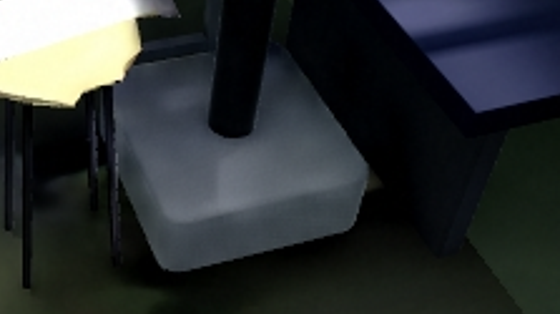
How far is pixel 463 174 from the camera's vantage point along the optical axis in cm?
251.5

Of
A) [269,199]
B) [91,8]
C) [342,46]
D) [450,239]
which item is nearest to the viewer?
[91,8]

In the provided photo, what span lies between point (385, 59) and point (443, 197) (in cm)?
40.6

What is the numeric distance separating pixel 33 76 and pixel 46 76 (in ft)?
0.089

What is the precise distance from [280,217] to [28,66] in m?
0.762

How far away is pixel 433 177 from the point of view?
8.669 ft

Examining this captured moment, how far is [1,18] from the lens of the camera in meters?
2.147

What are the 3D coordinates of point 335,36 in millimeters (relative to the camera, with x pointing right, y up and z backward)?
(165, 361, -2954)

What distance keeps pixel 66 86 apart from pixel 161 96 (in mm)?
590

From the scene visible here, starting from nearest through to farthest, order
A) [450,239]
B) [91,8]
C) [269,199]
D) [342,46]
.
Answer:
[91,8], [269,199], [450,239], [342,46]

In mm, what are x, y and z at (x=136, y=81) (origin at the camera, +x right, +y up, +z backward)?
(-391, 206, -2661)

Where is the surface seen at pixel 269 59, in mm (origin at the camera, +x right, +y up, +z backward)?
(-28, 281, -2811)

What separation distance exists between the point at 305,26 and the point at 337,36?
0.684ft

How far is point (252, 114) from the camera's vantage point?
252.6 centimetres

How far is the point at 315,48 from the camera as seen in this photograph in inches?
121.68

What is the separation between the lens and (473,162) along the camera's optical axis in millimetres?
2471

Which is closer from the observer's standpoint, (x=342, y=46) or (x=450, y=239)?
(x=450, y=239)

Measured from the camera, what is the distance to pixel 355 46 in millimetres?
2858

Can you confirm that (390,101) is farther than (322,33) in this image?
No

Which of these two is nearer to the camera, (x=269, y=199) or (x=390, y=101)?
(x=269, y=199)

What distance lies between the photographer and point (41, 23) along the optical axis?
7.067 feet

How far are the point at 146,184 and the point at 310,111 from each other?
51.9cm

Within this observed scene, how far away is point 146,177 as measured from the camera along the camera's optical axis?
242.4 centimetres
